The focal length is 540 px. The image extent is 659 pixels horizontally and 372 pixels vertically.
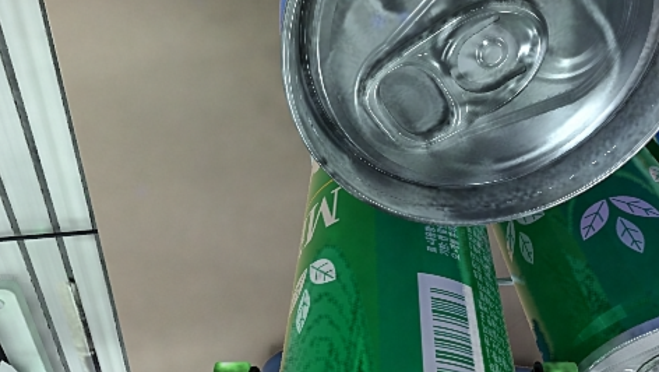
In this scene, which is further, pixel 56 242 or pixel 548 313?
pixel 56 242

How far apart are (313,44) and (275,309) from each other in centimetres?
27.0

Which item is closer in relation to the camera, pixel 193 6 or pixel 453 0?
pixel 453 0

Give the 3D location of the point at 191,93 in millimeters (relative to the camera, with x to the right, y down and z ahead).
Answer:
(-55, -38, 227)

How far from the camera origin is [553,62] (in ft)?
0.22

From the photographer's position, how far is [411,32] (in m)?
0.07

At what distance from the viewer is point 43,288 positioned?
503mm

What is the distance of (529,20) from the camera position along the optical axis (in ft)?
0.20

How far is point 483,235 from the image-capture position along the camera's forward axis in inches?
5.23

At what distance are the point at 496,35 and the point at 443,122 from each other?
0.01 meters

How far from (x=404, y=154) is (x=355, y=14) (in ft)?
0.07

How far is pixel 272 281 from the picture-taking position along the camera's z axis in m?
0.30

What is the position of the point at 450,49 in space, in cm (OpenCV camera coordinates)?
(1.5, -1.7, 6.5)

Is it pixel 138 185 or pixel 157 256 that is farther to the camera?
pixel 157 256

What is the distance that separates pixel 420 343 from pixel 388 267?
0.02 meters

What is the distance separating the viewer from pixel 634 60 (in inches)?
2.66

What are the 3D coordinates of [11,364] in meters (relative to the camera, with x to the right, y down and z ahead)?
(-0.302, 0.171, 0.543)

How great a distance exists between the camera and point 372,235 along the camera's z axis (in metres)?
0.12

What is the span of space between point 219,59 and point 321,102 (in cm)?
15.6

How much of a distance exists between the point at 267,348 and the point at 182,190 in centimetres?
13.5

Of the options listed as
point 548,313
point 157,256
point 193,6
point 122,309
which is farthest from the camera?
point 122,309

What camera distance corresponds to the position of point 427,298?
10.5 cm

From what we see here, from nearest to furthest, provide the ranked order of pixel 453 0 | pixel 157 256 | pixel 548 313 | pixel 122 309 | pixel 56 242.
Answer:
1. pixel 453 0
2. pixel 548 313
3. pixel 157 256
4. pixel 122 309
5. pixel 56 242
